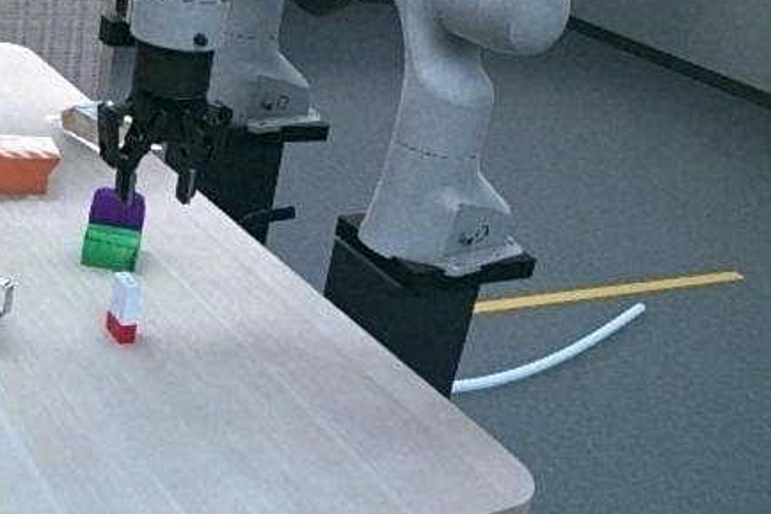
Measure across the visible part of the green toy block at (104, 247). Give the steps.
Physical size: about 6.2 cm
Opposite edges: (83, 244), (138, 252)
Size in pixels = sqrt((138 - 83)^2 + (252 - 244)^2) = 56 px
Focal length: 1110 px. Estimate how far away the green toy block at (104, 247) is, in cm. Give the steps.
Depth = focal length * physical size / size in pixels = 1110 * 6.2 / 56 = 122.9 cm
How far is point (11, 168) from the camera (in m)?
1.403
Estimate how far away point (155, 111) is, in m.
1.063
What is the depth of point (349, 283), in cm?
145.4
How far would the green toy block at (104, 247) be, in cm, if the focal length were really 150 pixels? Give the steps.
Depth = focal length * physical size / size in pixels = 150 * 6.2 / 56 = 16.6 cm
